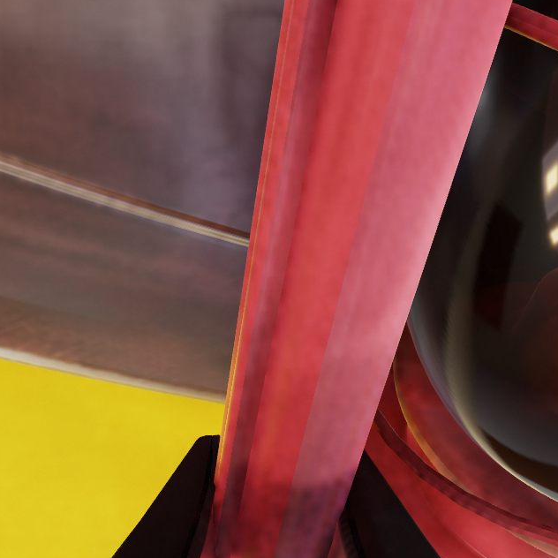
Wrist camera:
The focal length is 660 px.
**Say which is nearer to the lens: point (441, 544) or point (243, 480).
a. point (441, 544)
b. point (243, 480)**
b

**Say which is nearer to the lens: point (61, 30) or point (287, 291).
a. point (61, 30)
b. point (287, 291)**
b

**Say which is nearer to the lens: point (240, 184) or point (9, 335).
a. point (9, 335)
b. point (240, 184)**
b

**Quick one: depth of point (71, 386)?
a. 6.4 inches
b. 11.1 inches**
b

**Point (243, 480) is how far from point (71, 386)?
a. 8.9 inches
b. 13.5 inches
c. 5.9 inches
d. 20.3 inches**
a

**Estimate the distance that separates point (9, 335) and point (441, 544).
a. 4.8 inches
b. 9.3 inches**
a

